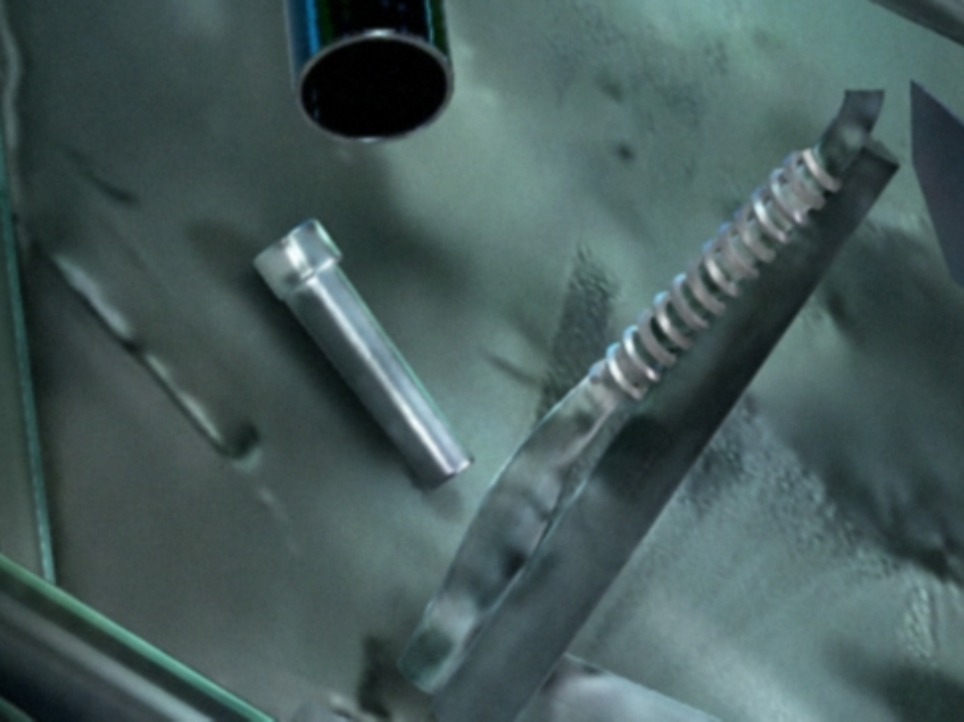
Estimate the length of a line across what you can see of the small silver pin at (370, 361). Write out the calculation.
Actual span ≈ 7.7 cm
Opposite edges: (282, 238), (453, 477)
Span in pixels = √((453 - 282)² + (477 - 238)²) = 294 px
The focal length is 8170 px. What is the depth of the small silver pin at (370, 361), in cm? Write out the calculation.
Distance = focal length × actual span / span in pixels = 8170 × 7.7 / 294 = 214.0 cm
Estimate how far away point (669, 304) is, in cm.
197.6
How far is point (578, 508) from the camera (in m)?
1.986
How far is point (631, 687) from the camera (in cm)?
205.0
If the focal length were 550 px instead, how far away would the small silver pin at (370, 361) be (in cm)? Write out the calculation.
Distance = focal length × actual span / span in pixels = 550 × 7.7 / 294 = 14.4 cm
